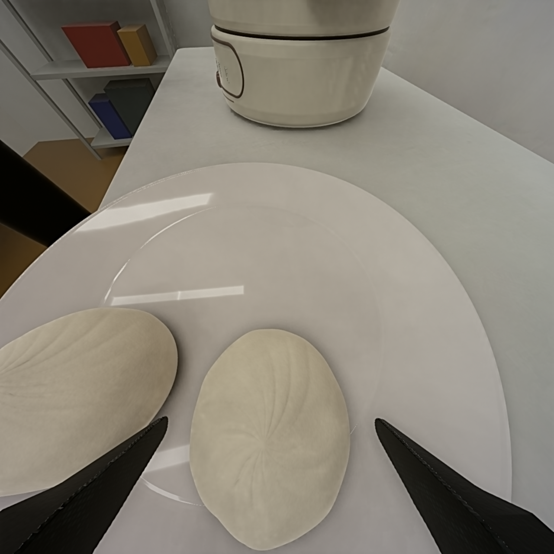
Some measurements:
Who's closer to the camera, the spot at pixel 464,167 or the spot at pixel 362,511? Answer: spot at pixel 362,511
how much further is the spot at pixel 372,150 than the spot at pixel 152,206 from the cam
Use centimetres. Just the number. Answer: 8.1
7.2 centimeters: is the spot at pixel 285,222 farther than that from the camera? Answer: Yes
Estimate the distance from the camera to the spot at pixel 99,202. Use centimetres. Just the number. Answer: 129.9
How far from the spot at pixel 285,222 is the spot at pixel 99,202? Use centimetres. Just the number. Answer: 191.3
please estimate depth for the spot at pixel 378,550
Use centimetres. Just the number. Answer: 6.6
